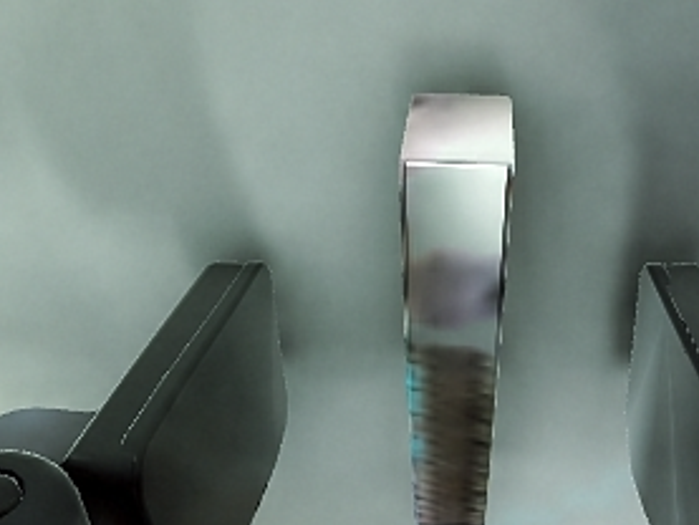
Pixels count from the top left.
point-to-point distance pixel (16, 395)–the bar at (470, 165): 0.09 meters.
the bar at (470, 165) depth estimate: 0.06 meters.
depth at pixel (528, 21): 0.06 meters.
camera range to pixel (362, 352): 0.09 meters.
